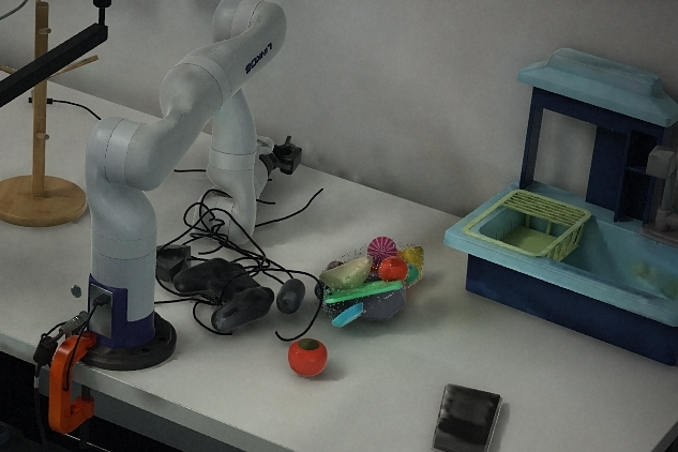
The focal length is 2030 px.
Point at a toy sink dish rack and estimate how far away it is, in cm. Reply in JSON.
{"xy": [552, 208], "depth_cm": 317.8}
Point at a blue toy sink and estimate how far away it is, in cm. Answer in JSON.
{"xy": [613, 274], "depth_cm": 317.4}
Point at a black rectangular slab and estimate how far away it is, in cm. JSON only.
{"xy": [450, 440], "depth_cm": 273.4}
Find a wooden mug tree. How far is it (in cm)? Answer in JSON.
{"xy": [45, 207], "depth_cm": 325.8}
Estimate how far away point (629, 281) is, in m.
3.16
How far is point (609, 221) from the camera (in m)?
3.16
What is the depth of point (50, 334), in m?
2.94
